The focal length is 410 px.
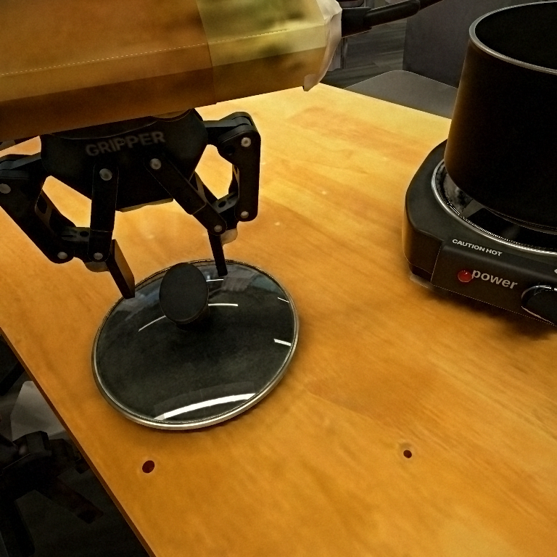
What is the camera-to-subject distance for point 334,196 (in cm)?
47.6

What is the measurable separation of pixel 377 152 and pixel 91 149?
0.412 metres

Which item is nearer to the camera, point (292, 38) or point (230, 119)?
point (292, 38)

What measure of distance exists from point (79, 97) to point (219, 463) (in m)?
0.237

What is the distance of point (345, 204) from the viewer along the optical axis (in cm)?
46.4

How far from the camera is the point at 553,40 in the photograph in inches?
13.29

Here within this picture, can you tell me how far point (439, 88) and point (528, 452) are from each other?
139.1 centimetres

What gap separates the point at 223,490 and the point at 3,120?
236 mm

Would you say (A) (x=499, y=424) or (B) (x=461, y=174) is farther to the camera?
(B) (x=461, y=174)

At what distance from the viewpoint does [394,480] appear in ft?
0.849

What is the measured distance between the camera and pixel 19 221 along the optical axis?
0.219m

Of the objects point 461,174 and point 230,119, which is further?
point 461,174

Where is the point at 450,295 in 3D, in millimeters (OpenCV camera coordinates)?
(150, 15, 361)

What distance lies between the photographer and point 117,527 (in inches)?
36.01

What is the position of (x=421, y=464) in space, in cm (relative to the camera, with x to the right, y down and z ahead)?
(9.2, 11.9, 26.4)

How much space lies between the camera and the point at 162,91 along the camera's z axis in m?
0.117

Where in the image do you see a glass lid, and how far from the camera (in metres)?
(239, 342), 0.310 metres

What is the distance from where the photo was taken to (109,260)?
25.4cm
